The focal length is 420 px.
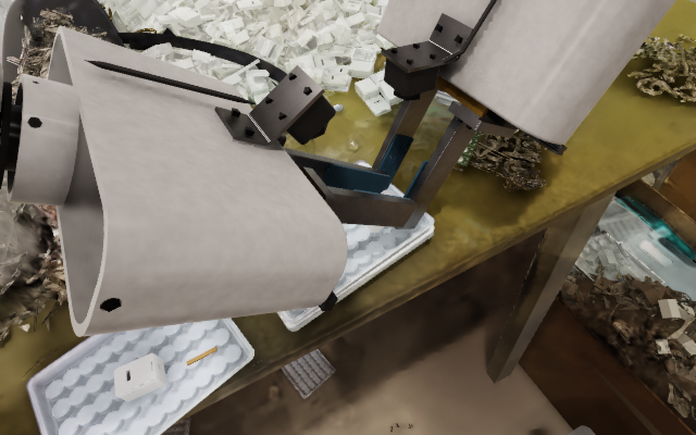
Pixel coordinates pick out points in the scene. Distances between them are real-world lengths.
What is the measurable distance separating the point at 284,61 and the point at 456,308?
0.76m

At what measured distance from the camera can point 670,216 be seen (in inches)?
31.30

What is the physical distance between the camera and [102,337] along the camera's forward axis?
30.1cm

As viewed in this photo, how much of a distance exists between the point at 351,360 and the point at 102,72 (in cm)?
91.2

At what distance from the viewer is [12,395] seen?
0.948ft

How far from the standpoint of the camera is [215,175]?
5.89 inches

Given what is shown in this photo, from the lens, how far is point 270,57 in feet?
1.51

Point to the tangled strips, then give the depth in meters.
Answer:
[474,140], 0.363 meters

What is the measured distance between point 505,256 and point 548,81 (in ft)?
3.19

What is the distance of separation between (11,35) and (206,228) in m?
0.48

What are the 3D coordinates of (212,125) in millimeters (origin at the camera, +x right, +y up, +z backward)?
(-60, 40, -184)

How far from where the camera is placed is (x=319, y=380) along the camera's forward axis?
0.96 m

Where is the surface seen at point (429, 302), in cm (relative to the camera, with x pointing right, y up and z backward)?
(20.3, -21.4, -105.2)

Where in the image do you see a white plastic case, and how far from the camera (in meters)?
(141, 371), 0.268 meters

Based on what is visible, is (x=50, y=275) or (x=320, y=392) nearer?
(x=50, y=275)

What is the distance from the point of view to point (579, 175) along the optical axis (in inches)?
13.65

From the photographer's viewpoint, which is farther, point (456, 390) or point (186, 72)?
point (456, 390)

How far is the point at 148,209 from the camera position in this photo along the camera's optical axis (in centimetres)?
11.7

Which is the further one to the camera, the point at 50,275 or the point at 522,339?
the point at 522,339
